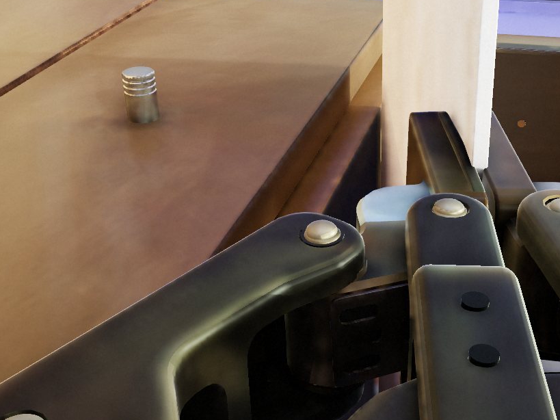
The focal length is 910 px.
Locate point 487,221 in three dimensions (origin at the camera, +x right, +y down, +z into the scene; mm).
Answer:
(28, 2, 120)

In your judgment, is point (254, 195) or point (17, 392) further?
point (254, 195)

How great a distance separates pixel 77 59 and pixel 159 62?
0.118ft

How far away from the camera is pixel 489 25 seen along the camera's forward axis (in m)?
0.130

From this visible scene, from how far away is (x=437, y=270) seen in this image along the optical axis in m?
0.101

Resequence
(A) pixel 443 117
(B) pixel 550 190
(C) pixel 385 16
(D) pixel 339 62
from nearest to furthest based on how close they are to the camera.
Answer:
(B) pixel 550 190, (A) pixel 443 117, (C) pixel 385 16, (D) pixel 339 62

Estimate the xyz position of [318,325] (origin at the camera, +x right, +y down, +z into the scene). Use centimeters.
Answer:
(0.5, 1.5, 11.9)

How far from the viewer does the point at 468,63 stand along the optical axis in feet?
0.463

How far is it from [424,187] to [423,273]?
0.042 metres

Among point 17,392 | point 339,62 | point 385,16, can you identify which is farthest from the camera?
point 339,62

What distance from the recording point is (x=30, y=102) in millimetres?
335

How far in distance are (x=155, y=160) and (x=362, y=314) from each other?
6.93 inches

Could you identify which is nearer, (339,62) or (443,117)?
(443,117)

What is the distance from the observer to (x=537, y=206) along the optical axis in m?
0.122

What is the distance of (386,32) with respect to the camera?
328 mm

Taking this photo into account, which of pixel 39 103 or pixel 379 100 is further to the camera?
pixel 379 100

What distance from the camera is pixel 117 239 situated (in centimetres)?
24.1

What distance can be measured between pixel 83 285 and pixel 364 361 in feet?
0.377

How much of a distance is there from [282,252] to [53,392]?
3.5cm

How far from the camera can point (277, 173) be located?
11.03 inches

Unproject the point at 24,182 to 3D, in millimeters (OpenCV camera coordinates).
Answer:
(-77, -8, 274)

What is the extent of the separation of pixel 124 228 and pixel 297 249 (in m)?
0.138

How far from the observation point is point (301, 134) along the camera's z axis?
0.992 feet
